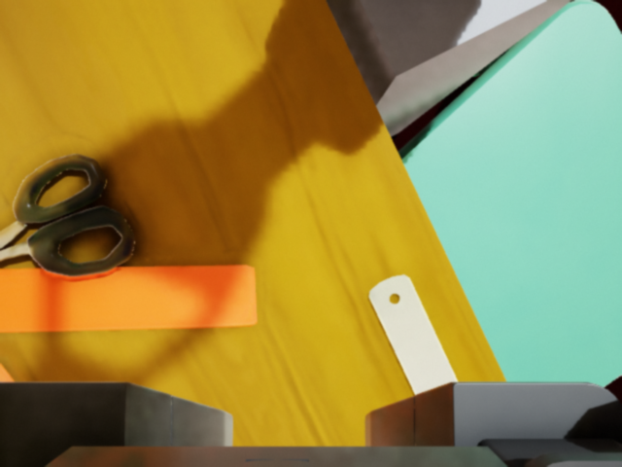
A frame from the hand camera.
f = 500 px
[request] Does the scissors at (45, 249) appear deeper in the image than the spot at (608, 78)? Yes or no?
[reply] No
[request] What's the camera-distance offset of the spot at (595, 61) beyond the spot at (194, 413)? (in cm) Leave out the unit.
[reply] 45.3
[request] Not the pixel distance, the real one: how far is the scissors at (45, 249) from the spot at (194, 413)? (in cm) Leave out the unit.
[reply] 21.0
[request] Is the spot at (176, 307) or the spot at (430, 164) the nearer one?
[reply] spot at (176, 307)
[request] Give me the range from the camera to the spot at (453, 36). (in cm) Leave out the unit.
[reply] 28.5
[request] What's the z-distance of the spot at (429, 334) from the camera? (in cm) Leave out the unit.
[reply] 29.3
